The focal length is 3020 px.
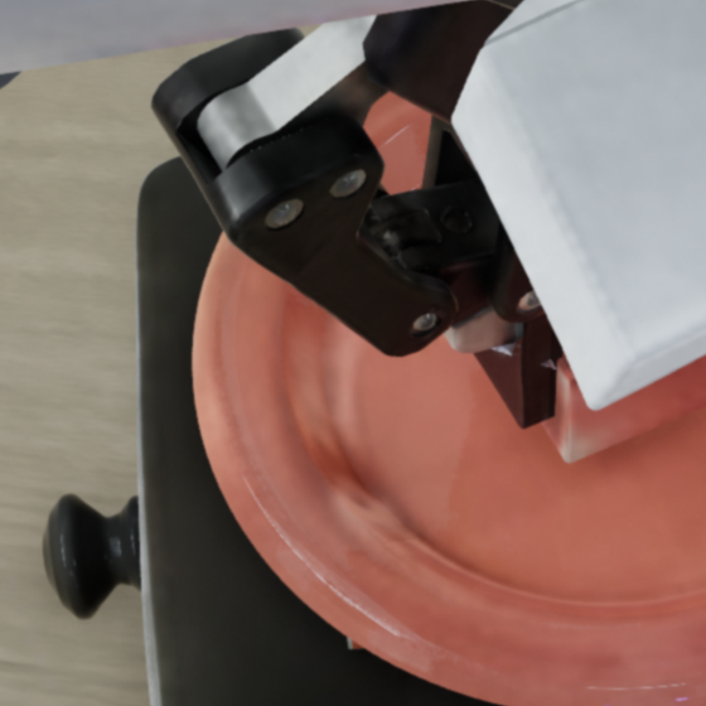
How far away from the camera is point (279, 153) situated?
413 millimetres

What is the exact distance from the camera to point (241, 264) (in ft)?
1.732

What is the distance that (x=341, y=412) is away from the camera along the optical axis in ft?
1.710

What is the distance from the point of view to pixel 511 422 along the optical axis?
20.41 inches

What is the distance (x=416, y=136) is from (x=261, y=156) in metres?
0.136

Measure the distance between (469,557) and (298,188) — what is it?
0.112 meters

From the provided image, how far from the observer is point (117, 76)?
67.2 cm

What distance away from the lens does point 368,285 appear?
1.437 ft

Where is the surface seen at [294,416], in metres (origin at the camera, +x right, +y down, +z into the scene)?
(-0.010, 0.011, 0.511)

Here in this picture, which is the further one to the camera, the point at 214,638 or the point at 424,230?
the point at 214,638

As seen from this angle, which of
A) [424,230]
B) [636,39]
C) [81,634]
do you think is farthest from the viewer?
[81,634]

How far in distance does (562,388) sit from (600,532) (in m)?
0.029

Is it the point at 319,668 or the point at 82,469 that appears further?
the point at 82,469

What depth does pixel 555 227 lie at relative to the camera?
0.305 m

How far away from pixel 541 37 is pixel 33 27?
10.6cm

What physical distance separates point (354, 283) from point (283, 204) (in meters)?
0.027

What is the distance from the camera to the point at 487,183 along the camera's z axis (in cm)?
32.3

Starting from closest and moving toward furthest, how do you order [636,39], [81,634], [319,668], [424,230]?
[636,39] < [424,230] < [319,668] < [81,634]

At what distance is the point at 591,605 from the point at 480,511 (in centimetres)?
2.7

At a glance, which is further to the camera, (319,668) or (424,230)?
(319,668)

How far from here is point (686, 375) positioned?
1.642ft

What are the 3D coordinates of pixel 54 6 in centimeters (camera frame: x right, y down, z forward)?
(-2.0, -2.4, 20.9)

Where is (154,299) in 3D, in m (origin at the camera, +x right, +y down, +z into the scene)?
(-0.036, -0.010, 0.556)
